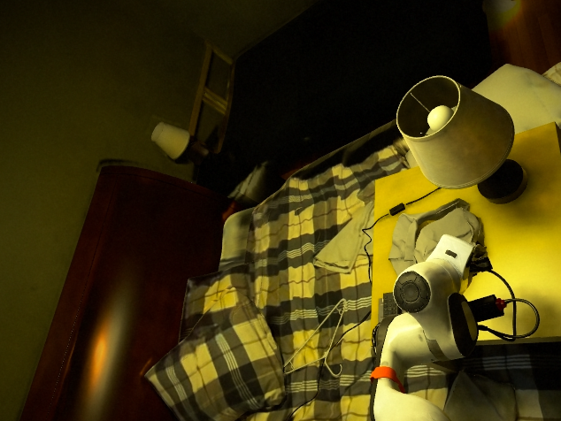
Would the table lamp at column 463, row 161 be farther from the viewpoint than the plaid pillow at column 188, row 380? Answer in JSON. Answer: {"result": false}
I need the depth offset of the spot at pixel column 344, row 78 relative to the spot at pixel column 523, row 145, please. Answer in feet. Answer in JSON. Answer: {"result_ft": 4.9}
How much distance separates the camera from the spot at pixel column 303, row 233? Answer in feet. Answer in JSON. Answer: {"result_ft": 7.6}
